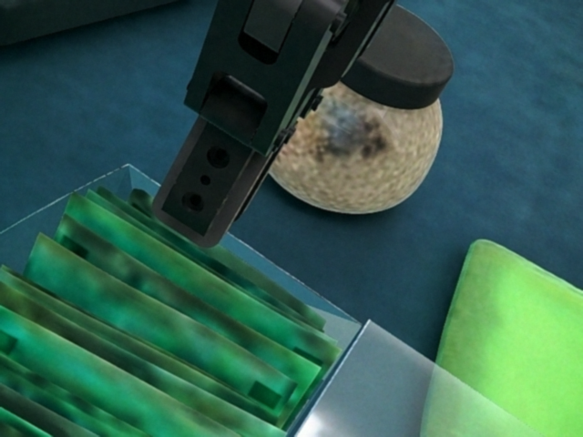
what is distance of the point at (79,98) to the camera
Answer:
roughly 0.546 metres
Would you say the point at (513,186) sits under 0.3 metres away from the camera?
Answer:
no
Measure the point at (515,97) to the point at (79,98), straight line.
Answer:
roughly 0.288 metres
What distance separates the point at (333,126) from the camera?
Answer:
roughly 0.520 metres
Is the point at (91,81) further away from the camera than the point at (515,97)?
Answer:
no
